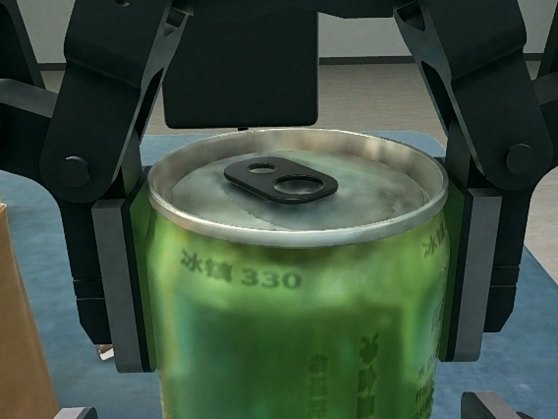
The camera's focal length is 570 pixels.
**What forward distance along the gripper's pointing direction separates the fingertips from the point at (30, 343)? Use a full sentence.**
Looking down the gripper's axis, the fingertips are behind the point at (30, 343) by 129 millimeters.

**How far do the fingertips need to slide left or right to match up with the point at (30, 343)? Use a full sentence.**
For the fingers to line up with the point at (30, 343), the hand should shift 115 millimeters to the left.

